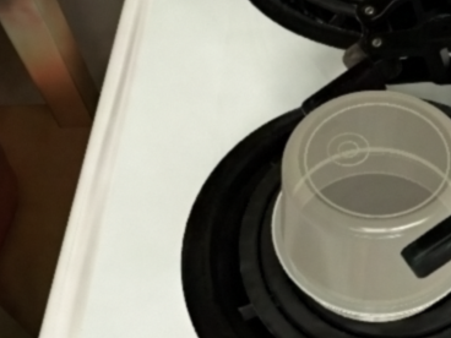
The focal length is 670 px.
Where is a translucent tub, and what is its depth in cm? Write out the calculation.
Position in the image: (357, 199)
Endpoints: (364, 90), (381, 322)
Apparent span = sqrt((381 - 364)^2 + (322 - 90)^2) = 233 px
Actual span ≈ 9.8 cm
Depth = focal length * actual span / apparent span = 670 * 9.8 / 233 = 28.2 cm
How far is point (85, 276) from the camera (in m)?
0.327
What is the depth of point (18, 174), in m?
0.849
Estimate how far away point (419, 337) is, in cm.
33.6
